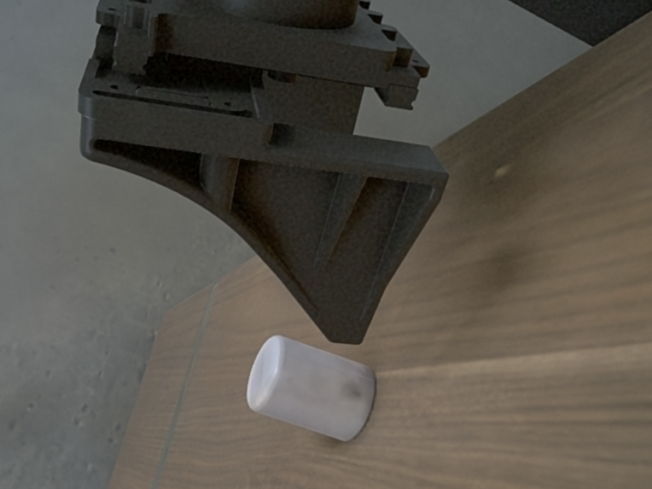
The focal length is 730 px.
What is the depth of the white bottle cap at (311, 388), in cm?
30.7
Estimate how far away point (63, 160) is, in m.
0.850
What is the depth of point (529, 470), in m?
0.201
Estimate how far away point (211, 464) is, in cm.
47.8
